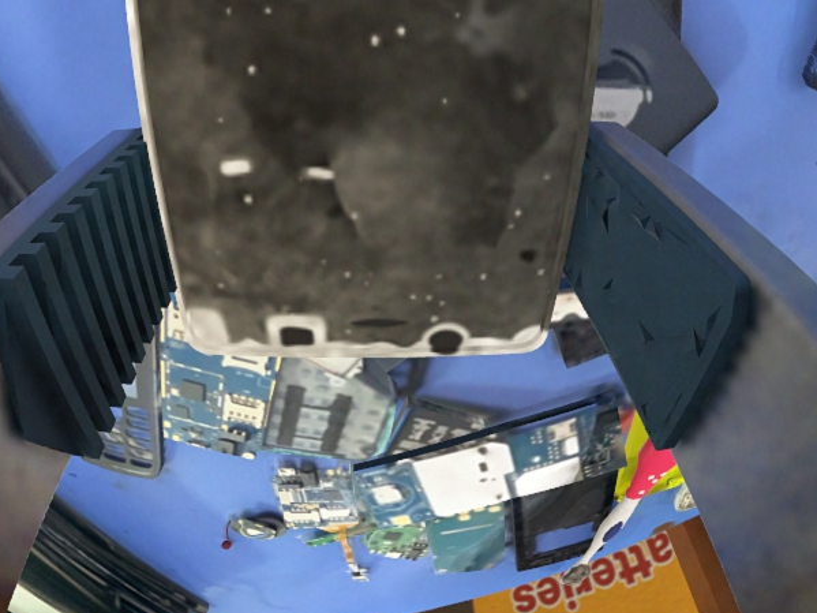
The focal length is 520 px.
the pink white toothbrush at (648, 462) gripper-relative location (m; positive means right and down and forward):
+0.117, +0.136, +0.039
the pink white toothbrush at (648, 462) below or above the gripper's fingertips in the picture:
below
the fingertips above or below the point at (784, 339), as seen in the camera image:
above
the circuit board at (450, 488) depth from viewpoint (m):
0.189
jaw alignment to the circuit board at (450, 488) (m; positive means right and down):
+0.035, +0.149
